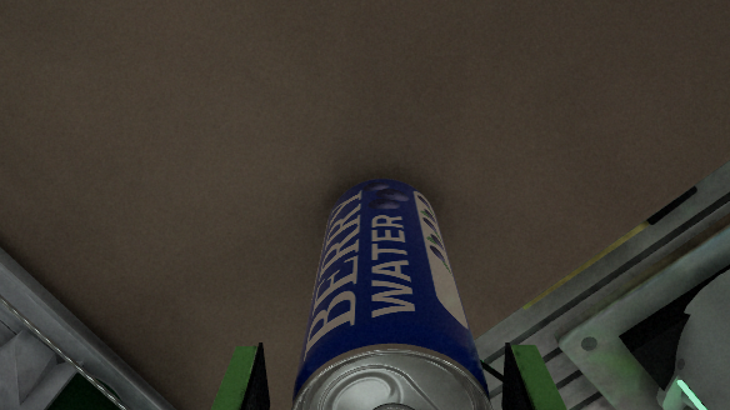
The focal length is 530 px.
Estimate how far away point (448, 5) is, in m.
0.223
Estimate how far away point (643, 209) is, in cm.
25.2
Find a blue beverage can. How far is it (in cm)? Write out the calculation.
Pixel: (430, 406)
Opposite edges: (304, 339), (473, 339)
Apparent span = 473 - 304 = 169 px
True span ≈ 4.6 cm
Depth = focal length · true span / apparent span = 530 · 4.6 / 169 = 14.4 cm
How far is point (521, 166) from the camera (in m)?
0.246
